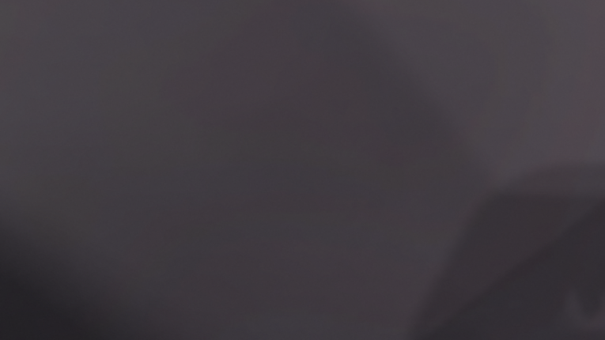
### Give me the depth of the spot at pixel (32, 58).
Roughly 10.1 centimetres.

### How far away does the spot at pixel (82, 335) sit from the point where this was shot?
About 9.7 centimetres from the camera.

### Please tell me the depth of the spot at pixel (567, 27) as seen from the camera.
That's 9.8 centimetres.

### In this picture, how far from the camera is the spot at pixel (193, 134)?
That's 9.9 centimetres.

### Next, the distance between the spot at pixel (32, 58) and the spot at pixel (111, 119).
Around 1.0 centimetres, point to point.

### Distance from the spot at pixel (175, 251) to the spot at pixel (193, 134)?
roughly 1.1 centimetres

